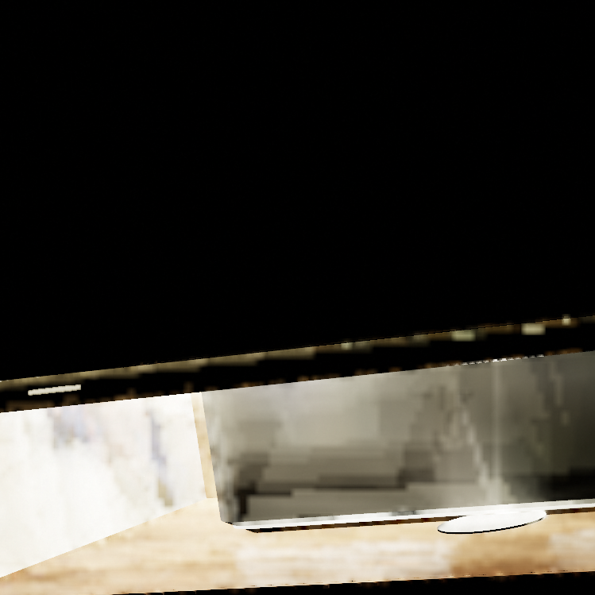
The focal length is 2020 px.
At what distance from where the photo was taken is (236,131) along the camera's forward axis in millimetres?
1899

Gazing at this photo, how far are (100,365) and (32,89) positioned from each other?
0.282 metres

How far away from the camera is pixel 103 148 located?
197.0 cm

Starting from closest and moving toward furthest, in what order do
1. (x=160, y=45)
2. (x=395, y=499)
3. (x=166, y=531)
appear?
(x=160, y=45)
(x=395, y=499)
(x=166, y=531)

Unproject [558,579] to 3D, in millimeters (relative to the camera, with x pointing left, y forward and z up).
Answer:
(-232, 1794, -251)

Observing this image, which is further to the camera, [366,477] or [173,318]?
[366,477]

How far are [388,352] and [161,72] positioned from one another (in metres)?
0.351

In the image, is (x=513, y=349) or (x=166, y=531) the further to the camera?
(x=166, y=531)

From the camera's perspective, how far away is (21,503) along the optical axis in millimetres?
2792

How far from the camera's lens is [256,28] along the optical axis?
1877mm

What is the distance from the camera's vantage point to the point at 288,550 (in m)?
2.124

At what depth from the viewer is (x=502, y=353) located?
5.893 feet

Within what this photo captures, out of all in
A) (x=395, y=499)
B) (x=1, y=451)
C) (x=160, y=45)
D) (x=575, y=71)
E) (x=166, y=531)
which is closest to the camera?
(x=575, y=71)

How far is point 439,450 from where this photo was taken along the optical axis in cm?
205.8

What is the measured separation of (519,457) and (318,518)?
0.244m

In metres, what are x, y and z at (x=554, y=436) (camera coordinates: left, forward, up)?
(-0.255, 1.998, -0.138)

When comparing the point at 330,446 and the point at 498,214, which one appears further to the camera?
the point at 330,446

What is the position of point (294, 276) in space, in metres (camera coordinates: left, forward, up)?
(0.003, 1.887, 0.020)

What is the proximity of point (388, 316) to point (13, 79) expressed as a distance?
466 mm

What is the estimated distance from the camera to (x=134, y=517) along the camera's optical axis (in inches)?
106.57

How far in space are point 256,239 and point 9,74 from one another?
12.63 inches

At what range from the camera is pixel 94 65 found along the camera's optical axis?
196.5 cm
